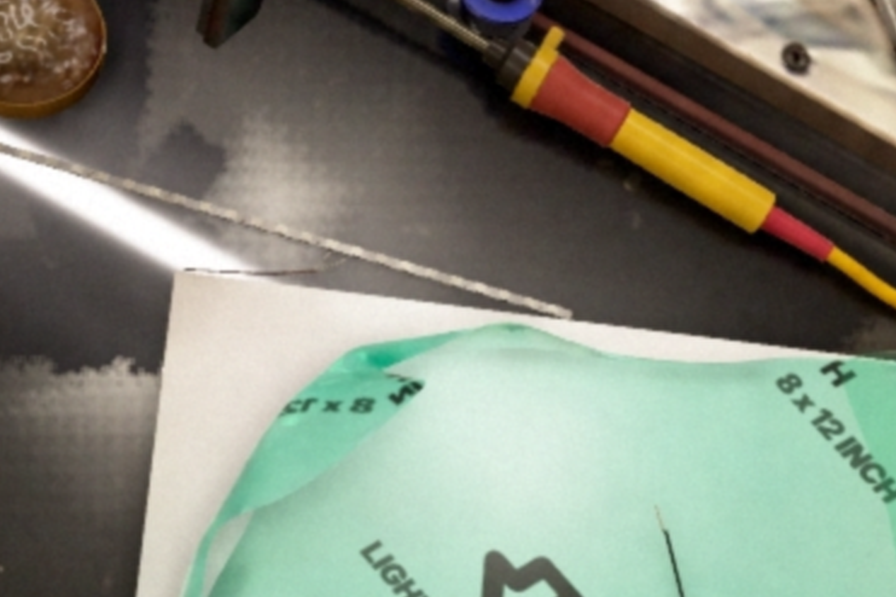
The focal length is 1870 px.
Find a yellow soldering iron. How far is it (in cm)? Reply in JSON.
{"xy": [522, 76], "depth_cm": 61.8}
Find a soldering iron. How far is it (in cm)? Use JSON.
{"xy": [778, 228], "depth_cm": 62.8}
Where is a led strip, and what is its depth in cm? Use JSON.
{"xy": [18, 153], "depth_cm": 58.9}
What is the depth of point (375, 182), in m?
0.614
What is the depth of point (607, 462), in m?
0.593
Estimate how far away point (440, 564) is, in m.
0.569
